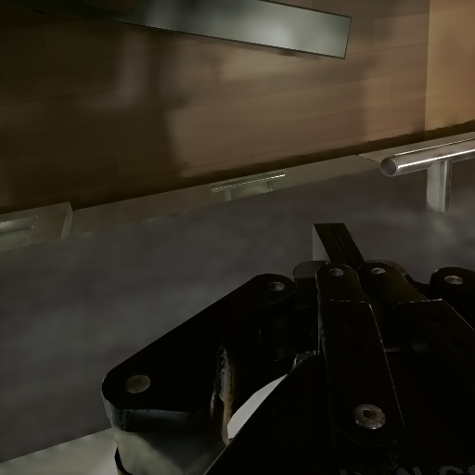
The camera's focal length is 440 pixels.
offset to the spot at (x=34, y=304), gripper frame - Left by 5.0 inches, down by 1.4 inches, forward by 0.6 inches
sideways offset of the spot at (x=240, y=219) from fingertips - Left by 1.3 inches
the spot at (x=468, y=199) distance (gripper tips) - 4.8 inches
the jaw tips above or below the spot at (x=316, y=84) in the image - Below
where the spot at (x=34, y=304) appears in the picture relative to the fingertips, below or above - Below
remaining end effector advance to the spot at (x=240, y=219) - 3.5 inches
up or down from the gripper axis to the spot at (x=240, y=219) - Down
